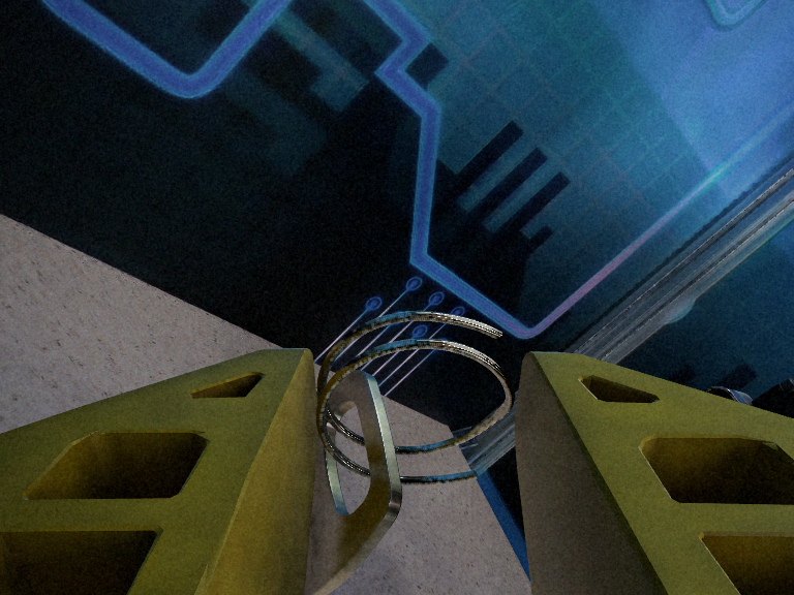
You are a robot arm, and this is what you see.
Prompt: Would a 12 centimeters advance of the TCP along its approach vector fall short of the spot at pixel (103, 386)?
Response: yes

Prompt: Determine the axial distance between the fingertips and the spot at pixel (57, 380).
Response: ~0.272 meters

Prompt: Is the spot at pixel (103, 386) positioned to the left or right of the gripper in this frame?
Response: left

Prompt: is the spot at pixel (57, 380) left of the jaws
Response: yes

